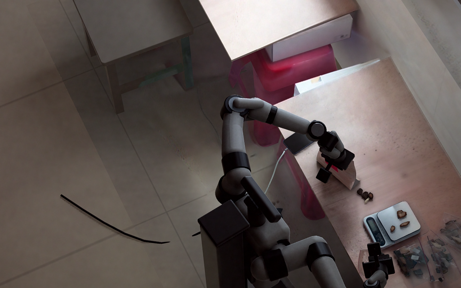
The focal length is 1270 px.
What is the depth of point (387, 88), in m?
4.92
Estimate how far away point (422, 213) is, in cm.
464.6
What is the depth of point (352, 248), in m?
4.58
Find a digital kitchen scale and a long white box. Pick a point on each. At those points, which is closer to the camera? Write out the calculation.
Digital kitchen scale: pixel (385, 219), depth ≈ 460.5 cm
Long white box: pixel (320, 36), depth ≈ 510.7 cm
Compare the depths: 460.5 < 510.7
Closer: digital kitchen scale
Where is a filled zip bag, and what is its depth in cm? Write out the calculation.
Pixel: (414, 266)
Edges: (406, 244), (422, 283)
Span in the image = sqrt((422 - 406)^2 + (283 - 244)^2) = 42 px
Actual span ≈ 15.2 cm
Depth = focal length * actual span / span in the image = 1270 * 15.2 / 42 = 459.6 cm
